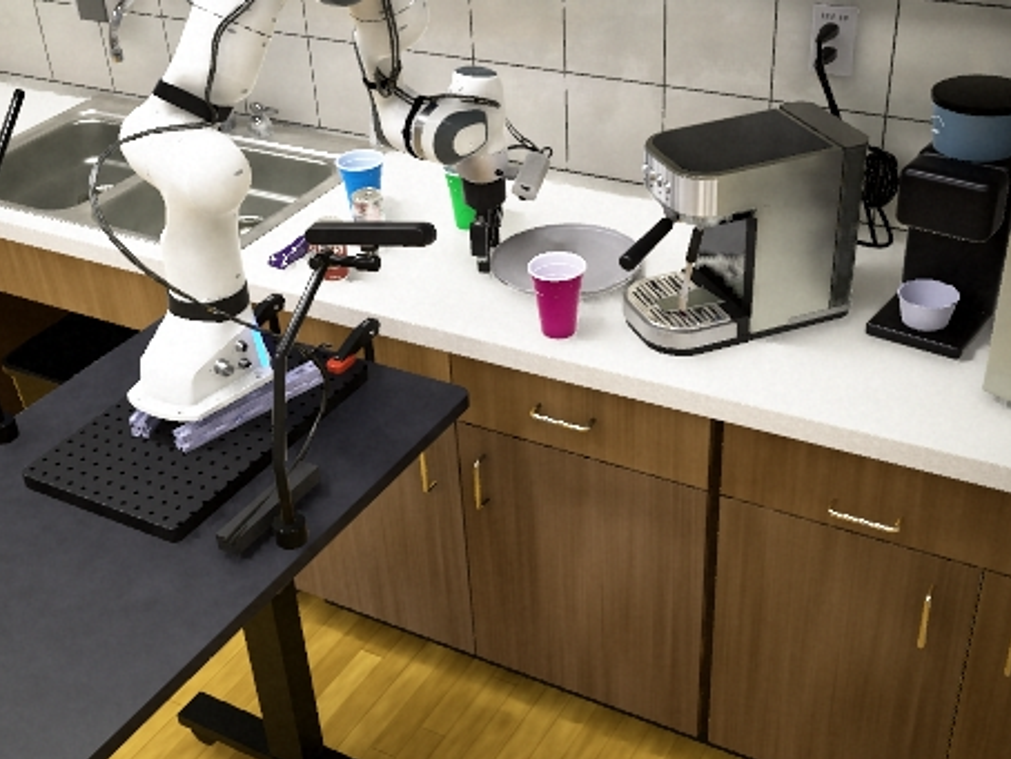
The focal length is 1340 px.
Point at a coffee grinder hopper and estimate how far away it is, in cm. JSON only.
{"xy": [1007, 96], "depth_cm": 191.3}
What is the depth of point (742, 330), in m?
2.06
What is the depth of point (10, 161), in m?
2.93
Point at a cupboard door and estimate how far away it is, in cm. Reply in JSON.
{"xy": [617, 559], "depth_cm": 227.3}
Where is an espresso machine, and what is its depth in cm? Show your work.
Position in the image: (791, 163)
Edges: (732, 346), (756, 111)
Apparent span = √((756 - 732)² + (346 - 111)²) = 236 px
Actual span ≈ 36.1 cm
Distance from the camera = focal length × actual span / apparent span = 1340 × 36.1 / 236 = 205.0 cm
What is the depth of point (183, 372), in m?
1.89
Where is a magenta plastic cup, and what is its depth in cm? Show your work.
Position in the image: (553, 292)
Edges: (556, 252), (556, 340)
Apparent span = 340 - 252 = 88 px
Actual span ≈ 14.0 cm
Distance from the camera = focal length × actual span / apparent span = 1340 × 14.0 / 88 = 213.2 cm
